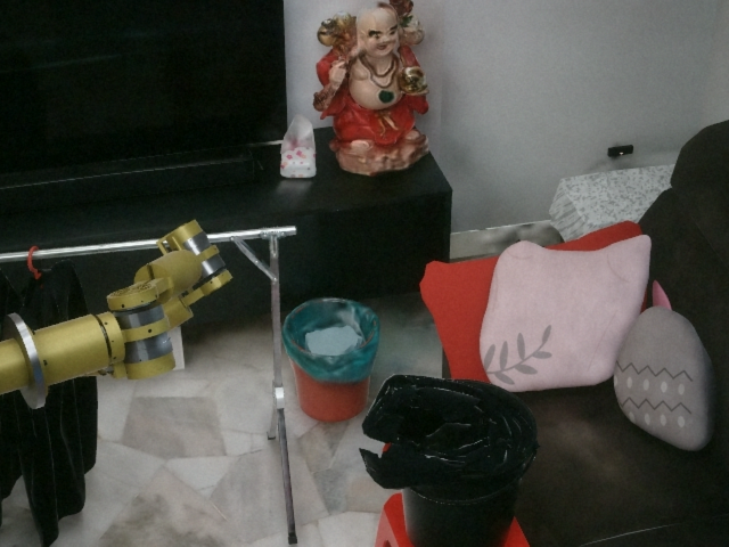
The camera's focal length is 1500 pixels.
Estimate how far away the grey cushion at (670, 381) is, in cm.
358.6
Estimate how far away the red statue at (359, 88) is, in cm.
432.5
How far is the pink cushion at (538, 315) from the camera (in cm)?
369.3
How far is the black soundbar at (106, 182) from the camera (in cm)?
430.3
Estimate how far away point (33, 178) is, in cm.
415.3
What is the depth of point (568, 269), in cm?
373.7
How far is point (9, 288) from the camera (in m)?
3.74
